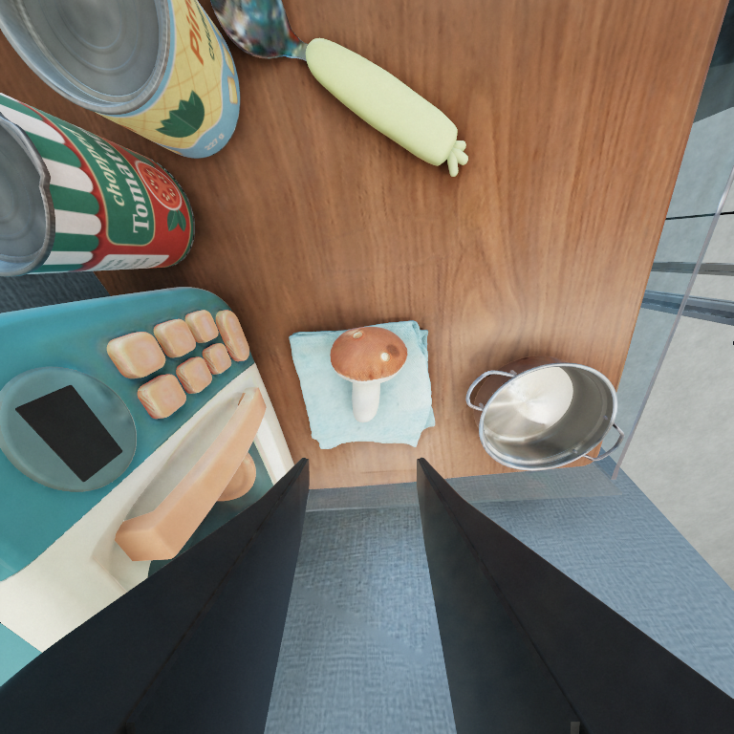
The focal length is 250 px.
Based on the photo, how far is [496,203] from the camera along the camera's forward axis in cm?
15.7

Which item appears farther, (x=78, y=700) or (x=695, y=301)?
(x=695, y=301)

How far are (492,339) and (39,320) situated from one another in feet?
0.77

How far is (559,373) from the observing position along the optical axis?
0.20 metres

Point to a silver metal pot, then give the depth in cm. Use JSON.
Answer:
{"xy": [559, 401], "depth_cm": 21.3}

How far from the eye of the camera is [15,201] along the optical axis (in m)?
0.10

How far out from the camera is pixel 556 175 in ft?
0.49

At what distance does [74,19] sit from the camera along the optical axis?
0.313 ft

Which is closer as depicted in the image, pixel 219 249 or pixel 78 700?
pixel 78 700

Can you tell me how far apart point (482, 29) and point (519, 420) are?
0.25 m

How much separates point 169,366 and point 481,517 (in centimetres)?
14.8

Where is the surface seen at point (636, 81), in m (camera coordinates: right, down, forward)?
(0.144, -0.153, 0.132)

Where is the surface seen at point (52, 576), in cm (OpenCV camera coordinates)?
(-9.6, 6.4, 7.5)

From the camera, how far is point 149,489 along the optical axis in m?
0.12

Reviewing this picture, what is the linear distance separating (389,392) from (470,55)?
0.666ft

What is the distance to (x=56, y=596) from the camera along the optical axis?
0.248 ft

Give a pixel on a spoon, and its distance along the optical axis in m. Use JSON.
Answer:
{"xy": [274, 32], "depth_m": 0.127}

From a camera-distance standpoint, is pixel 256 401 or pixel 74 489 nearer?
pixel 74 489

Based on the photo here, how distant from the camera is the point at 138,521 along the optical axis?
10.0 cm
